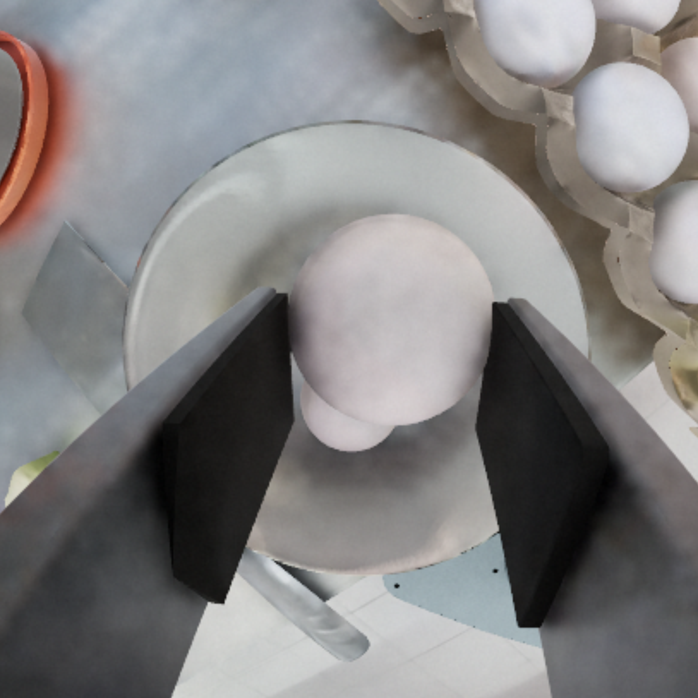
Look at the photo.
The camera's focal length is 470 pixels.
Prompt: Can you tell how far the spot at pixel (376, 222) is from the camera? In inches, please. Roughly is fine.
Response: Roughly 3 inches

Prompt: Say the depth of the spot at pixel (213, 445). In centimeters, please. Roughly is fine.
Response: Roughly 5 centimeters

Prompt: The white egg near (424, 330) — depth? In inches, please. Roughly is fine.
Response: Roughly 3 inches

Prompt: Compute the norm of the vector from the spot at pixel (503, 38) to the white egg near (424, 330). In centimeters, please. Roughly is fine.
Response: Roughly 12 centimeters

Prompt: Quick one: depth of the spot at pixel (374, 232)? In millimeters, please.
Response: Roughly 83 millimeters

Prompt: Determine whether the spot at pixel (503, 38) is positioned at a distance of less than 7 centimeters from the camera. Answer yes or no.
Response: No

